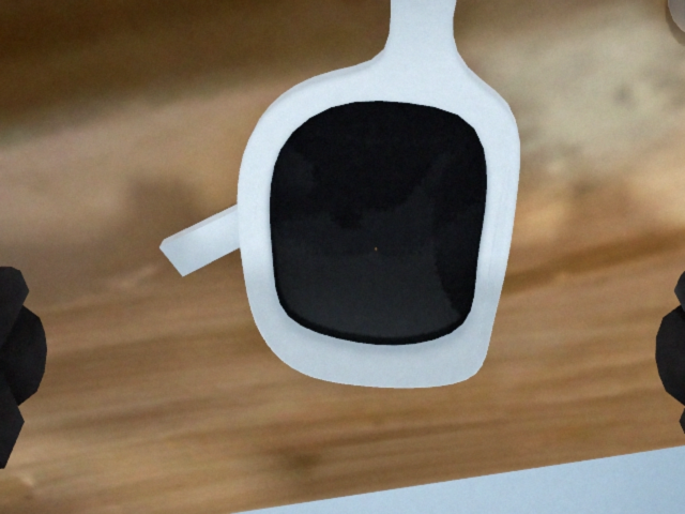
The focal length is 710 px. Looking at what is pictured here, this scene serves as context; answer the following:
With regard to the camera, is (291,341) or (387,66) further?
(291,341)

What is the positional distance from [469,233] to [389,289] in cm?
1.9

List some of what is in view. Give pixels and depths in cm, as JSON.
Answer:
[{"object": "white rectangular sunglasses", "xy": [378, 316], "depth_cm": 13.9}]

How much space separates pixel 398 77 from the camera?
0.11 meters

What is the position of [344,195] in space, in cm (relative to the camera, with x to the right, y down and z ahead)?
(0.0, -1.0, 12.1)

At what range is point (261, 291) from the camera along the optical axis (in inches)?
5.37

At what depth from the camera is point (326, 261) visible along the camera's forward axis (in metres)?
0.13

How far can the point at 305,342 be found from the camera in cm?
14.5

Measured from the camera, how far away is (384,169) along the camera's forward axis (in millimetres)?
118

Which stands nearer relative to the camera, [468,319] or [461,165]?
[461,165]

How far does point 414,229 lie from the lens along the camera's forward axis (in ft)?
0.41

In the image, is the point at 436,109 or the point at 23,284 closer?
the point at 23,284

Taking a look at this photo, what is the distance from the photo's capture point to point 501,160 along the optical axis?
114 mm

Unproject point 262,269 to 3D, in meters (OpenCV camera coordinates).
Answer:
(-0.015, 0.002, 0.133)

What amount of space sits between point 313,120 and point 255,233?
0.080 ft

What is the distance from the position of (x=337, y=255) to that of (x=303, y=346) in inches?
1.03

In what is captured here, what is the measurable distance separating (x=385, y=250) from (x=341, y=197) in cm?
1.3

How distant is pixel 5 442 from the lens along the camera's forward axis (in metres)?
0.08
